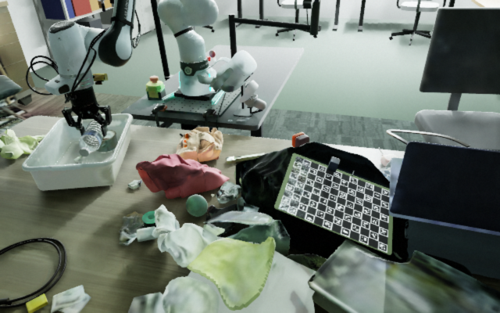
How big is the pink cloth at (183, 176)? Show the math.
Physical size ≈ 25.5 cm
Edges: (140, 176), (225, 176)
Apparent size = 225 − 140 = 85 px
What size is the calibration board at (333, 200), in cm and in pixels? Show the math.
Physical size ≈ 26.5 cm
Edges: (282, 181), (392, 223)
Apparent size = √((392 − 282)² + (223 − 181)²) = 118 px
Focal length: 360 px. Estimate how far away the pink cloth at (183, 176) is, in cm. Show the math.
Depth = focal length × physical size ÷ apparent size = 360 × 25.5 ÷ 85 = 108.0 cm
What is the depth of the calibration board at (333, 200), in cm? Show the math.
Depth = focal length × physical size ÷ apparent size = 360 × 26.5 ÷ 118 = 80.8 cm
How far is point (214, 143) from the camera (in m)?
1.169
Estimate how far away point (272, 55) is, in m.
2.258
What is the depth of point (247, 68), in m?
1.398
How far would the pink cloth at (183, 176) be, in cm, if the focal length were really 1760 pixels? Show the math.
Depth = focal length × physical size ÷ apparent size = 1760 × 25.5 ÷ 85 = 528.0 cm
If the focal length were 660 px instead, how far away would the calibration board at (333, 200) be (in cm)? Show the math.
Depth = focal length × physical size ÷ apparent size = 660 × 26.5 ÷ 118 = 148.2 cm
